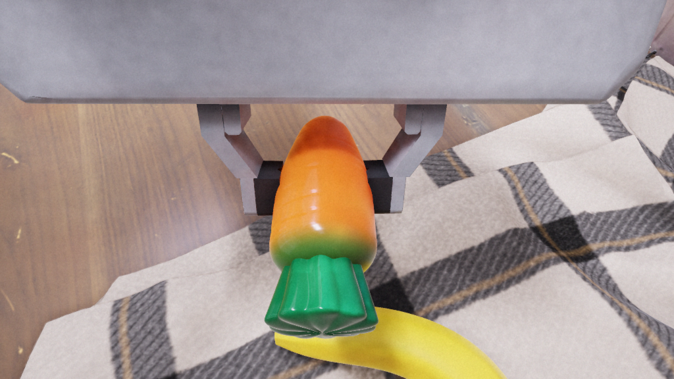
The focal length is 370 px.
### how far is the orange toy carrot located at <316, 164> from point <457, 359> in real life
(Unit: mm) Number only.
147

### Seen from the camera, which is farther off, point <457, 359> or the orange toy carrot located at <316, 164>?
point <457, 359>

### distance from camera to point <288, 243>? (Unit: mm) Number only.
119

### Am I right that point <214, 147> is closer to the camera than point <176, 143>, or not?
Yes

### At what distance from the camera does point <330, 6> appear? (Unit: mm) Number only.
103

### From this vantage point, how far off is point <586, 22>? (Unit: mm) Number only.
108

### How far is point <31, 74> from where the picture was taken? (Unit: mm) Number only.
107

